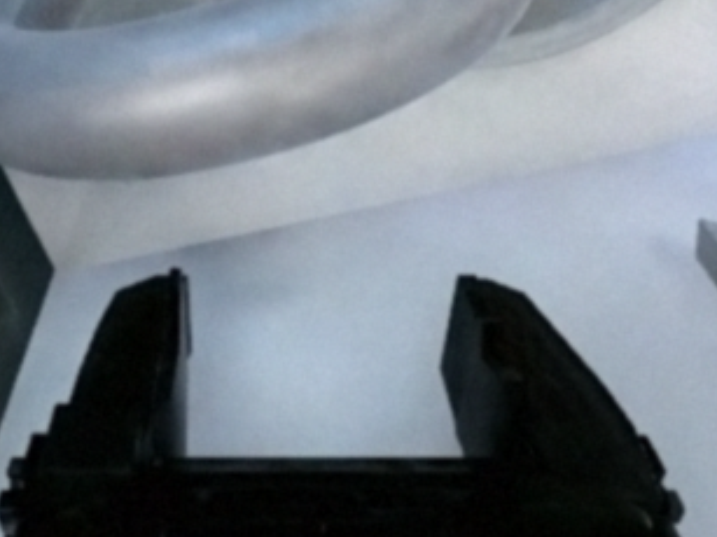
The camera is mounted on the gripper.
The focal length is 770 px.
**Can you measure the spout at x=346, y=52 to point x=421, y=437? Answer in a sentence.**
From the spout at x=346, y=52 to point x=421, y=437 it is 13.6cm.

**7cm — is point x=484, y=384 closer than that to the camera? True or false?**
False

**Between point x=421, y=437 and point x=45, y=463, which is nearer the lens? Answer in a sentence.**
Of point x=45, y=463 and point x=421, y=437, the camera is closer to point x=45, y=463.

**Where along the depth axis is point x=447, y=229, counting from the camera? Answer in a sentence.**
Point x=447, y=229 is at a depth of 26.9cm.

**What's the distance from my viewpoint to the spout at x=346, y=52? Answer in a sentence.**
The z-distance from the camera to the spout at x=346, y=52 is 8.4cm.

